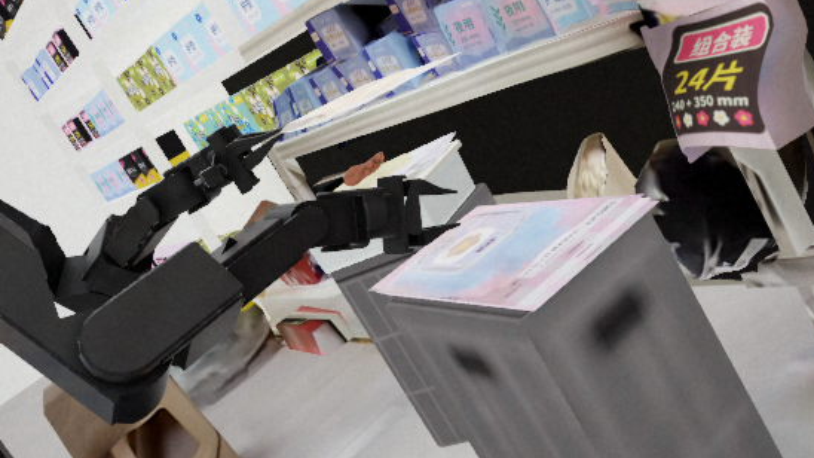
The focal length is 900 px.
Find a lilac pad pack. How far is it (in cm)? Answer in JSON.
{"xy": [743, 94], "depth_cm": 111.9}
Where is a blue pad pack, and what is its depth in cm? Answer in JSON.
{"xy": [418, 5], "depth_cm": 165.7}
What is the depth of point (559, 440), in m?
1.112
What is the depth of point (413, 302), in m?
1.283
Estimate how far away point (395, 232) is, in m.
1.165
